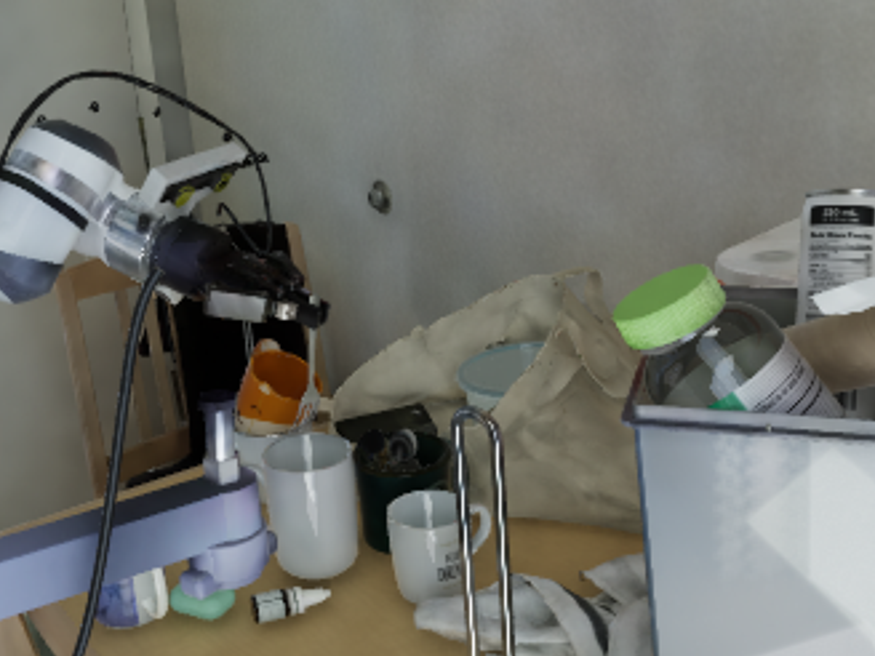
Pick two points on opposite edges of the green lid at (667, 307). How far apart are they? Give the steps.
Physical span ≈ 5.7 cm
Endpoints: (622, 331), (718, 282)
Apparent span = √((718 - 622)² + (331 - 282)²) = 108 px
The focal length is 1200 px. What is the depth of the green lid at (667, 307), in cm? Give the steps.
Depth = focal length · physical span / apparent span = 1200 · 5.7 / 108 = 63.3 cm
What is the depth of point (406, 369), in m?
1.563
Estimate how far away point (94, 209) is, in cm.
117.3
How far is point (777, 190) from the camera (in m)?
1.416
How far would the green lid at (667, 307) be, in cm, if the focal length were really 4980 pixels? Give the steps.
Depth = focal length · physical span / apparent span = 4980 · 5.7 / 108 = 262.8 cm
